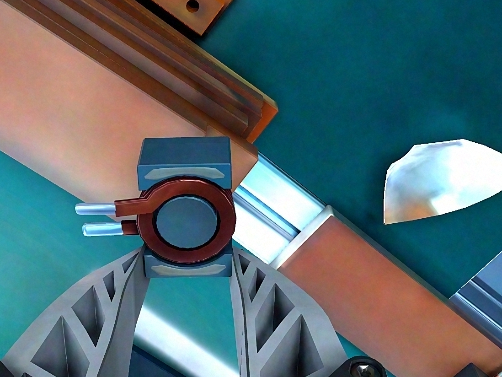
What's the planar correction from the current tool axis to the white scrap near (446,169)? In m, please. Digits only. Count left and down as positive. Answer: (-0.109, 0.036)
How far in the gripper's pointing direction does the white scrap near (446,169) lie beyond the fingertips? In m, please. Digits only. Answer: 0.105
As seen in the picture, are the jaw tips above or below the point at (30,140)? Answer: below
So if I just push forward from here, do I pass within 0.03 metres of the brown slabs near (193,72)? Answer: yes
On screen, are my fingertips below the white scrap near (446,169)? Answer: yes
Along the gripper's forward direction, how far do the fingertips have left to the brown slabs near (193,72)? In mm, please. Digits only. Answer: 85
